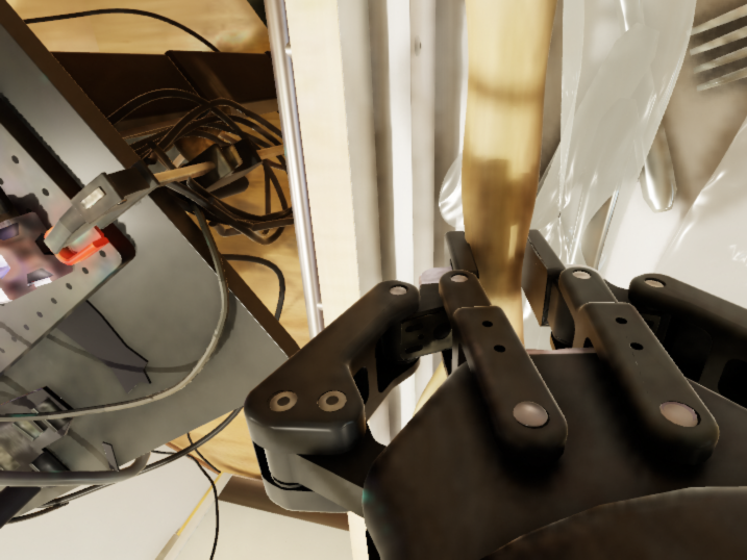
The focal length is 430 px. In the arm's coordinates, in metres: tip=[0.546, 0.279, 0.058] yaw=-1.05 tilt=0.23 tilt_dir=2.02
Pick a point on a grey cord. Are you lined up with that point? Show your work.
Grey cord: at (116, 405)
Going straight down, the gripper lands at: (496, 207)
Error right in the picture ≈ -0.266 m
Error up in the picture ≈ -0.156 m
Picture right, in the arm's axes = (cos(yaw), sin(yaw)) = (cos(-1.05), sin(-1.05)) = (0.498, -0.867)
Picture up, in the arm's axes = (-sin(yaw), cos(yaw)) = (0.867, 0.498)
Move = error right × picture right + error up × picture up = -0.266 × (0.498, -0.867) + (-0.156) × (0.867, 0.498) = (-0.268, 0.153) m
New position = tip + move = (0.546, 0.279) + (-0.268, 0.153) = (0.278, 0.432) m
Distance to move = √((-0.268)² + 0.153²) = 0.309 m
Lined up (within 0.02 m)? 0.309 ≥ 0.02, so no
